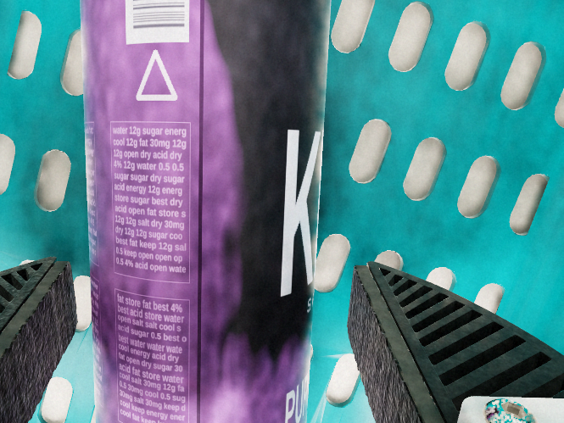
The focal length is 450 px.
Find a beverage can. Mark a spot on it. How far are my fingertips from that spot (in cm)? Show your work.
Where the fingertips would meet: pixel (214, 291), depth ≈ 13.0 cm
Beverage can: pixel (176, 318), depth ≈ 8.9 cm
Forward = object depth - fingertip depth = 8.9 - 13.0 = -4.1 cm
Right of the fingertips ≈ -0.5 cm
Down from the fingertips ≈ -0.1 cm
Total distance = √(forward² + right² + down²) = √((-4.1)² + (-0.5)² + (-0.1)²) = 4.1 cm
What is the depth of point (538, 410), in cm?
6.6
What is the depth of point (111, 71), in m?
0.085
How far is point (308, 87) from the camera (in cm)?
9.1
